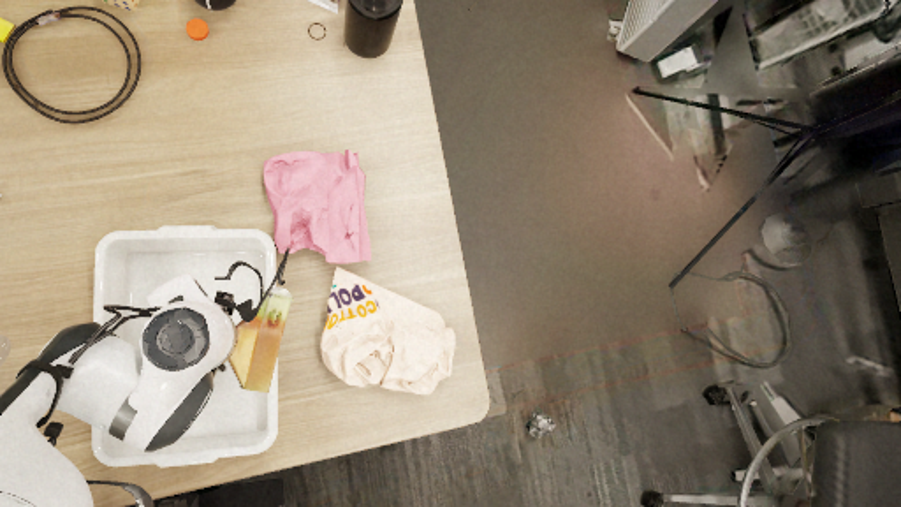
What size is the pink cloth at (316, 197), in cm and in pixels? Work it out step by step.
Physical span ≈ 18.3 cm
Edge pixels: (313, 151), (320, 253)
Apparent span = √((320 − 313)² + (253 − 151)²) = 102 px
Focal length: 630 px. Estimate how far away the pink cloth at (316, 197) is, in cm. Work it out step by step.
Distance from the camera = focal length × physical span ÷ apparent span = 630 × 18.3 ÷ 102 = 113.0 cm
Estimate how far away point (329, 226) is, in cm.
110.7
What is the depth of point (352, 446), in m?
1.103
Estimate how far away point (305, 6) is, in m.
1.196
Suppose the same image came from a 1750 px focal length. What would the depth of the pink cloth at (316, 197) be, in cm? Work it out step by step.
Distance from the camera = focal length × physical span ÷ apparent span = 1750 × 18.3 ÷ 102 = 314.0 cm
